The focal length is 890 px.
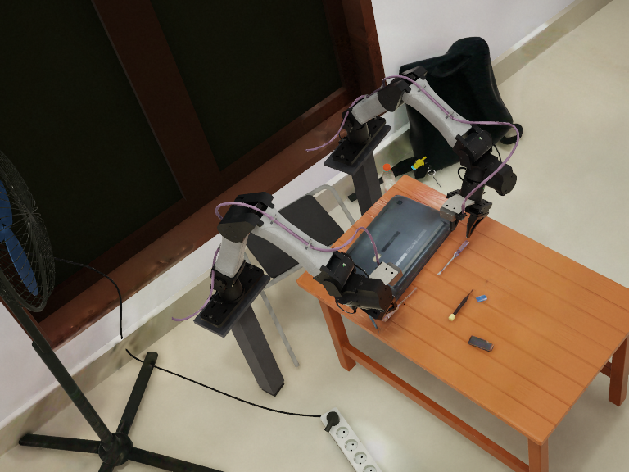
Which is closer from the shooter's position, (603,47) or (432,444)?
(432,444)

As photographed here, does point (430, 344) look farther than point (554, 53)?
No

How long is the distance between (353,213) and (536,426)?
4.172 feet

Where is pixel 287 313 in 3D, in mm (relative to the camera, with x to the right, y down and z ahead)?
(-86, 249, 2871)

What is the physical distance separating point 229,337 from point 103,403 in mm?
442

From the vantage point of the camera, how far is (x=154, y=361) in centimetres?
283.5

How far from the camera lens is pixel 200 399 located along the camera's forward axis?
8.954 ft

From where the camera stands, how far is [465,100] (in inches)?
117.24

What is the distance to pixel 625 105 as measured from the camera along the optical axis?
3.154 meters

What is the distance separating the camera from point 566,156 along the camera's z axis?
3.058 m

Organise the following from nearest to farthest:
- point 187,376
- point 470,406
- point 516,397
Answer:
point 516,397
point 470,406
point 187,376

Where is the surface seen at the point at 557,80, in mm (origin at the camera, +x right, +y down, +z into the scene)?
(900, -575, 3304)

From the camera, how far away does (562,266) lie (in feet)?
7.324

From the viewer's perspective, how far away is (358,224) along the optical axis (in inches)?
96.77

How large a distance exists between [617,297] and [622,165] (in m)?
0.969

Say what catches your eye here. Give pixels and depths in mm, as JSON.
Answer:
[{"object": "white power strip", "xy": [340, 428], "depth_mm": 2544}]

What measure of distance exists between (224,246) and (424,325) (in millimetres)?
533

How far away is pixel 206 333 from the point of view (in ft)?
9.470
